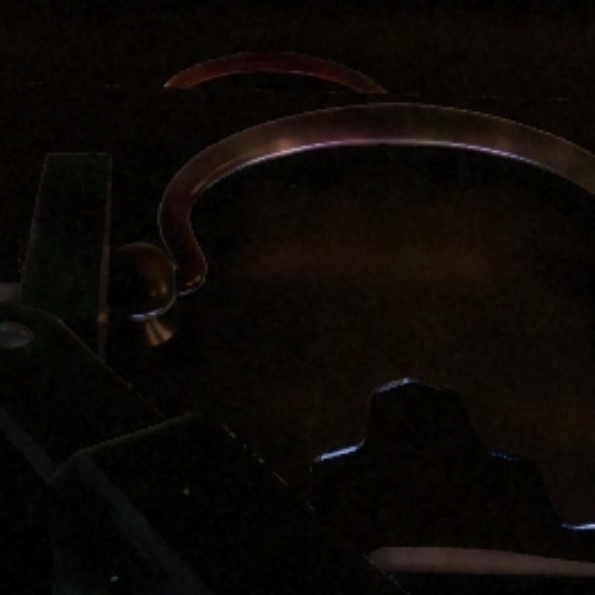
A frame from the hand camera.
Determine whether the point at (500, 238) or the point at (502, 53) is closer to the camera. The point at (500, 238).
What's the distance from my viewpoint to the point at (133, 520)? Roughly 95 mm.
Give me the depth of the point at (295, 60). Roughly 360 mm.
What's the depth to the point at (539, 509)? Roughly 163 mm.
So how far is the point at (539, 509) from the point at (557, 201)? Roughly 45 mm.
